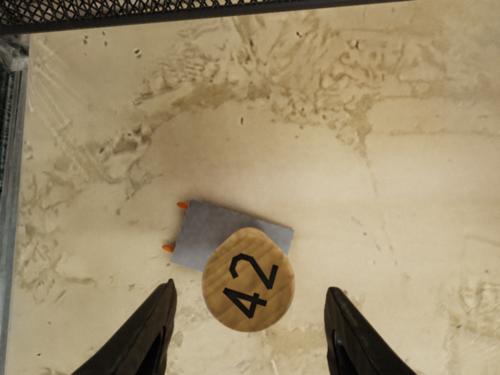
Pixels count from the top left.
range to the black mesh container at pixel 160,15: 114 mm.
tool-frame up/down offset to the black mesh container at pixel 160,15: 93 mm up.
fingertip-to-pixel 286,59 displacement: 24 mm to the right, 70 mm up and 147 mm forward.
